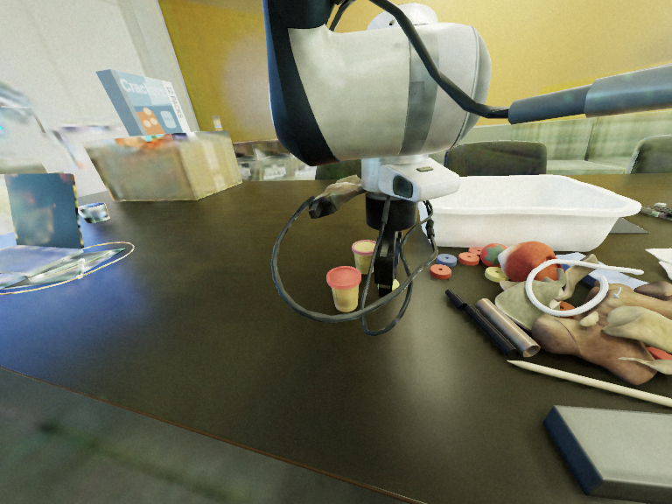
From this vantage point, how far off is the white cable near (595, 301)? 28.8 cm
Is the laptop near (33, 209) further away from the camera than the carton near (165, 176)? (yes/no) no
How much farther from the camera is pixel (17, 382) than pixel (350, 357)? 84.5 cm
Could you estimate how far pixel (334, 108) is from the camera? 17.4 cm
Estimate the true distance between the laptop near (33, 209) and pixel (334, 108). 104.0 cm
Please give distance of the carton near (165, 176) from the beige cylinder near (526, 341). 138.5 cm
Which is farther from the spot the photo was taken from, the beige cylinder near (526, 341) or pixel (667, 491)? the beige cylinder near (526, 341)
